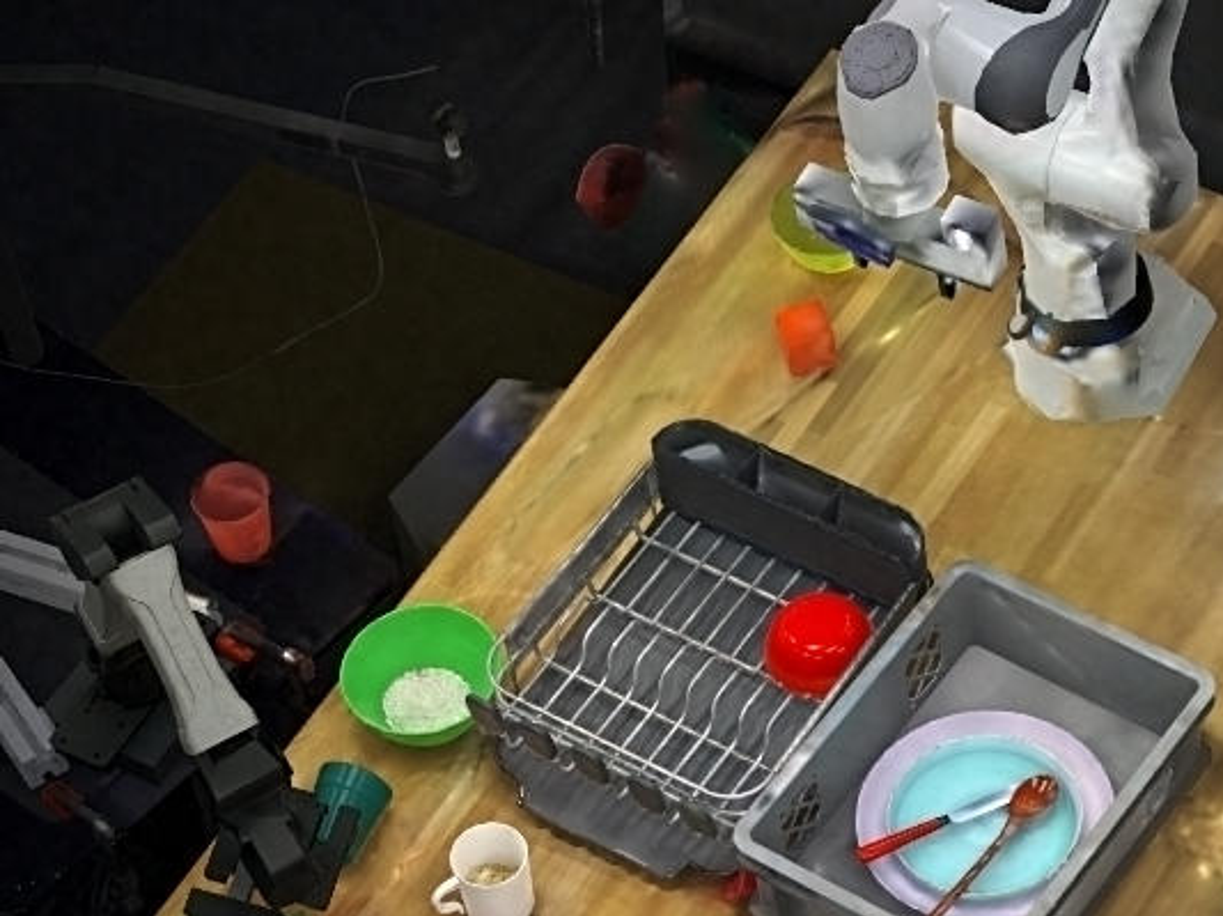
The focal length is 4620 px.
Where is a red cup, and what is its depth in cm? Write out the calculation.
Location: (235, 513)
Endpoints: (230, 462), (230, 562)
Apparent span = 562 - 462 = 100 px
True span ≈ 10.1 cm
Distance = focal length · true span / apparent span = 4620 · 10.1 / 100 = 466.6 cm
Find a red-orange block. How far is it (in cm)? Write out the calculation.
Location: (813, 345)
Endpoints: (796, 305), (815, 371)
Apparent span = √((815 - 796)² + (371 - 305)²) = 69 px
True span ≈ 7.1 cm
Distance = focal length · true span / apparent span = 4620 · 7.1 / 69 = 475.4 cm
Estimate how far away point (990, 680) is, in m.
4.479
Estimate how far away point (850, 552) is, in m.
4.437
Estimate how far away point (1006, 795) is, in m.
4.374
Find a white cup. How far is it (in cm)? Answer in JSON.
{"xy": [501, 901], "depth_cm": 430.5}
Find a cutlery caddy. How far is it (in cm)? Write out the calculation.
Location: (831, 536)
Endpoints: (652, 445), (926, 573)
Apparent span = √((926 - 652)² + (573 - 445)²) = 302 px
True span ≈ 30.8 cm
Distance = focal length · true span / apparent span = 4620 · 30.8 / 302 = 471.2 cm
